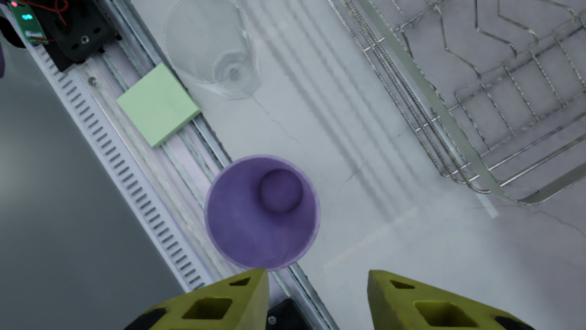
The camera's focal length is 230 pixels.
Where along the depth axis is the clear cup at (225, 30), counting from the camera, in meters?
The depth is 0.250 meters.
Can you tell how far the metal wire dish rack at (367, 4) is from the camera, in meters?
Estimated at 0.178 meters.
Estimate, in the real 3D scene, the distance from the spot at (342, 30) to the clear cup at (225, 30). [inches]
My estimate is 5.7 inches.
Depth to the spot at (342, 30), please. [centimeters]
The camera is 28.8 centimeters from the spot at (342, 30).
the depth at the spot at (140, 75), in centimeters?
The spot at (140, 75) sits about 30.6 centimeters away.
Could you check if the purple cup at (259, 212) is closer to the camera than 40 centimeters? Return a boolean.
True
